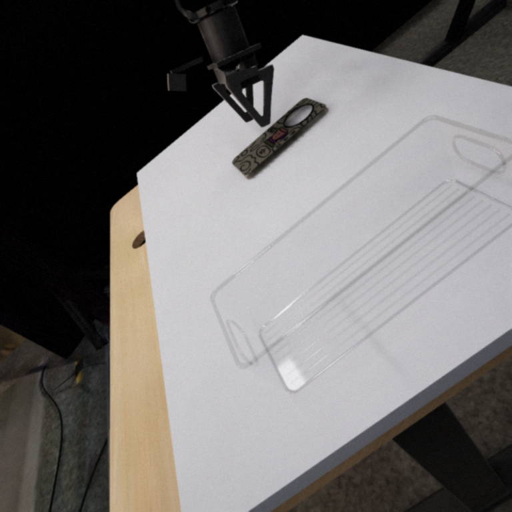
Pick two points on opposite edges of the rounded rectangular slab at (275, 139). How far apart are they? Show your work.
True size ≈ 16.6 cm
Edges: (239, 171), (319, 102)
Size in the image = sqrt((319 - 239)^2 + (171 - 102)^2) = 106 px
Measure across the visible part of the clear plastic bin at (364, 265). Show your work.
True size ≈ 11.8 cm
Edges: (329, 194), (413, 303)
Size in the image = sqrt((413 - 329)^2 + (303 - 194)^2) = 138 px
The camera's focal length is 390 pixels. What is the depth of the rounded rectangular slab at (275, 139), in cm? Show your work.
Depth = focal length * true size / size in the image = 390 * 16.6 / 106 = 61.1 cm
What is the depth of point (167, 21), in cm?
150.7
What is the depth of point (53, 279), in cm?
149.7
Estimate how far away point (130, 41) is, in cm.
148.4
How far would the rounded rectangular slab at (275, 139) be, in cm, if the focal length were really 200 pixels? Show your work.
Depth = focal length * true size / size in the image = 200 * 16.6 / 106 = 31.3 cm
